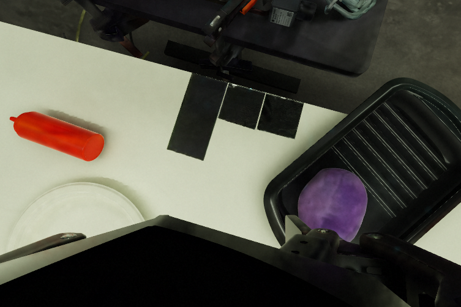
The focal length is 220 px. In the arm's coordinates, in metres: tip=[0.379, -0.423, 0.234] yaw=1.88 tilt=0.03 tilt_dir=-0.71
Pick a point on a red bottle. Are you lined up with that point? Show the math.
Red bottle: pixel (46, 133)
Where the gripper would land: (234, 194)
Error right in the image: about -0.215 m
Error up in the image: about 0.075 m
Image right, in the arm's axes = (cos(yaw), sin(yaw)) = (cos(1.88), sin(1.88)) = (-0.304, 0.953)
Image up, in the arm's axes = (-sin(yaw), cos(yaw)) = (-0.953, -0.304)
Move = error right * image right + error up * image up = -0.215 * (-0.304, 0.953) + 0.075 * (-0.953, -0.304) = (-0.006, -0.228) m
New position = tip + move = (0.379, -0.423) + (-0.006, -0.228) = (0.373, -0.651) m
Distance to move = sqrt((-0.006)^2 + (-0.228)^2) = 0.228 m
Lined up (within 0.02 m)? 0.228 >= 0.02, so no
